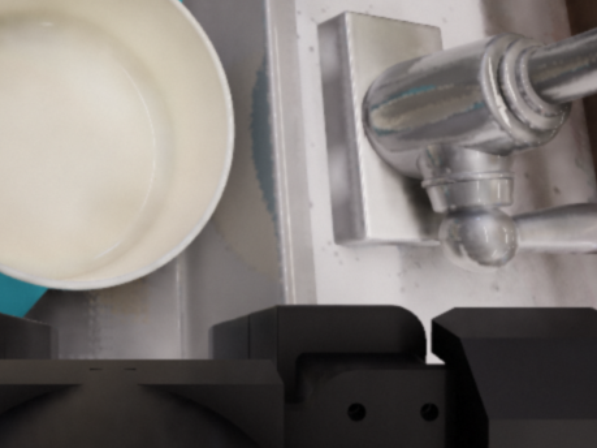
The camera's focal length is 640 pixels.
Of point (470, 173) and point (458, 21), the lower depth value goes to point (470, 173).
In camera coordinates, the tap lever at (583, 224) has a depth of 25.0 centimeters.
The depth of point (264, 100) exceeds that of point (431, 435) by 13.3 centimeters.
